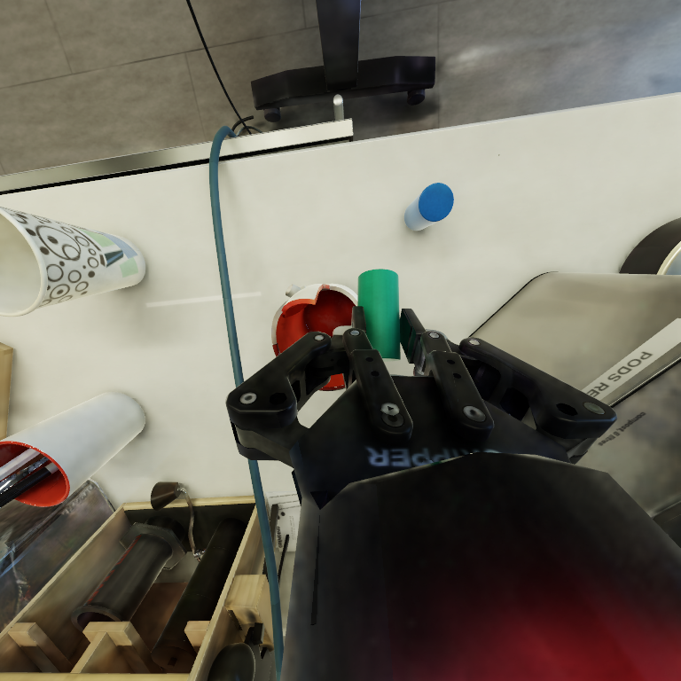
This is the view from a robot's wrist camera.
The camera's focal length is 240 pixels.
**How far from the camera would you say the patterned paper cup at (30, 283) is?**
232 mm

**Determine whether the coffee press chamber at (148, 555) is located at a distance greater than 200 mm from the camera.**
yes

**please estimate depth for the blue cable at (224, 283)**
232 mm

